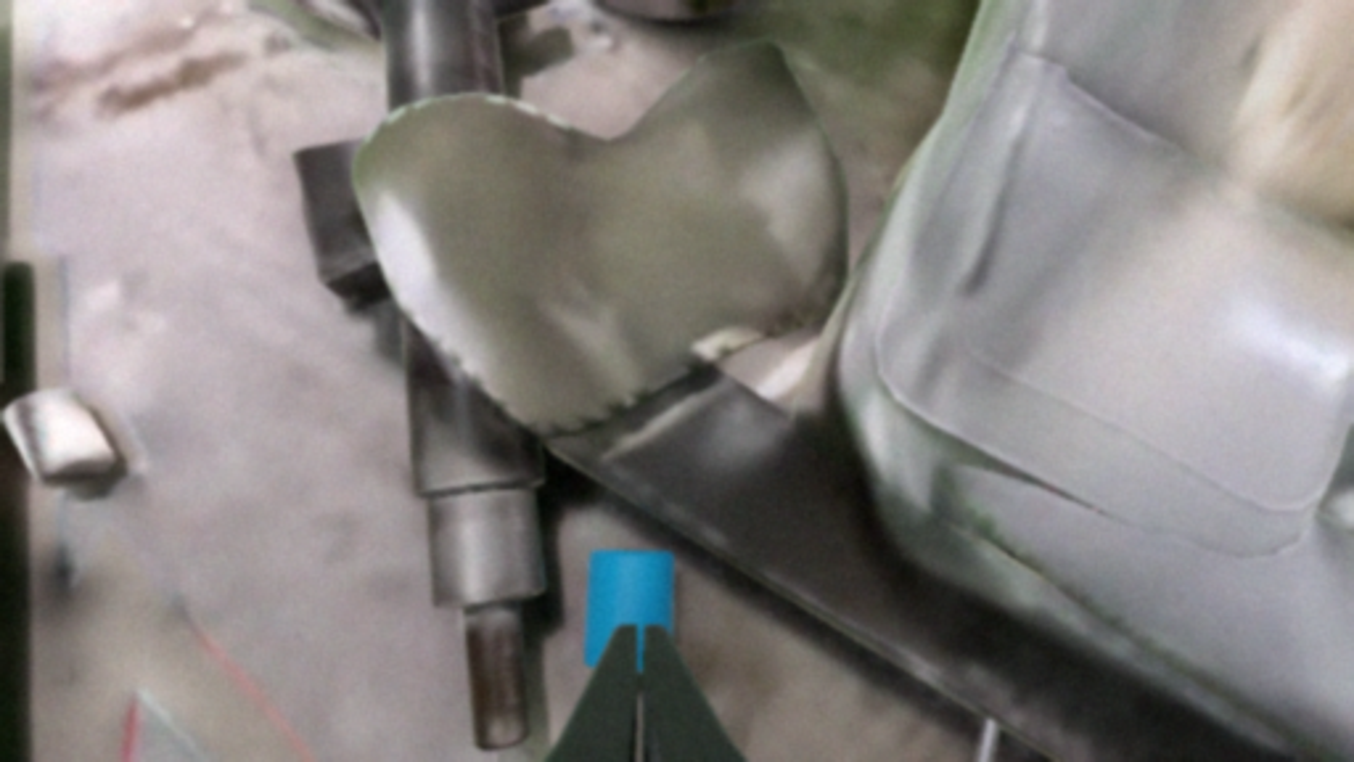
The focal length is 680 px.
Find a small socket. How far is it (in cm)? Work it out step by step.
Location: (38, 424)
Endpoints: (32, 391), (81, 481)
Span in pixels = sqrt((81 - 32)^2 + (481 - 391)^2) = 102 px
Real span: about 1.9 cm
Depth = focal length * real span / span in pixels = 680 * 1.9 / 102 = 12.7 cm
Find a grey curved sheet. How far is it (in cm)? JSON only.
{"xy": [694, 234], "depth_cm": 13.7}
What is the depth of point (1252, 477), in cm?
8.4
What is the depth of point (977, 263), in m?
0.088
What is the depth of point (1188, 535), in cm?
8.8
